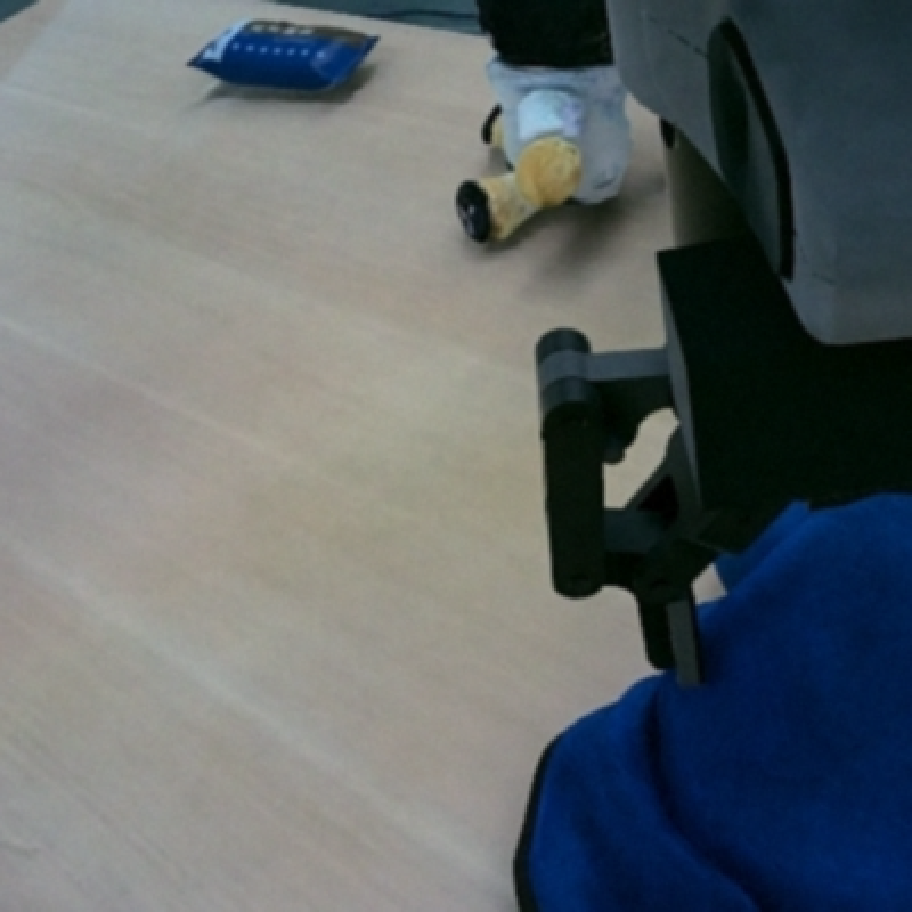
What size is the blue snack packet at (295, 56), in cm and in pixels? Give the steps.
Real size: about 11.2 cm
Edge pixels: (200, 51), (362, 60)
Size in the image = sqrt((362 - 200)^2 + (60 - 51)^2) = 162 px
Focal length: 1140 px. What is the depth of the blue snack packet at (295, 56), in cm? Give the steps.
Depth = focal length * real size / size in the image = 1140 * 11.2 / 162 = 78.8 cm
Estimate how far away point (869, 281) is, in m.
0.118
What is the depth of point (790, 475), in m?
0.148
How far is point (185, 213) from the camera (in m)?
0.670
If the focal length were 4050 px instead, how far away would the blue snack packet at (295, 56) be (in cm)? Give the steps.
Depth = focal length * real size / size in the image = 4050 * 11.2 / 162 = 280.0 cm
